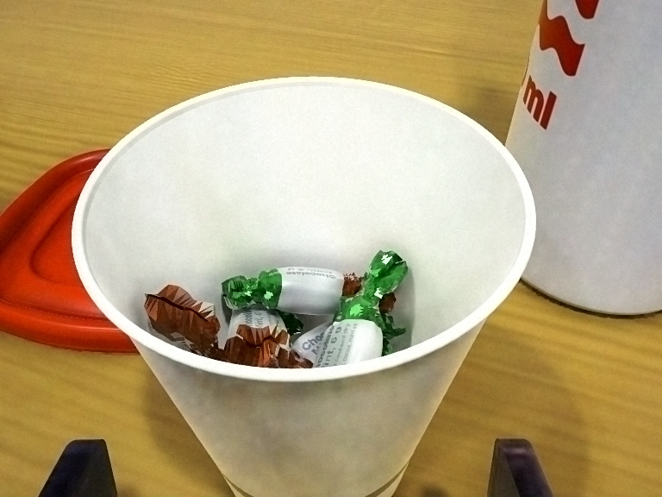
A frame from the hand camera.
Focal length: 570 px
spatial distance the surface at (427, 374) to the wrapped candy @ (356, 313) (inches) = 2.1
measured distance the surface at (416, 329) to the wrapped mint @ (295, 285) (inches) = 1.6
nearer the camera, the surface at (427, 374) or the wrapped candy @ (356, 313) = surface at (427, 374)
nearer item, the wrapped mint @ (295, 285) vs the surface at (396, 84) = wrapped mint @ (295, 285)
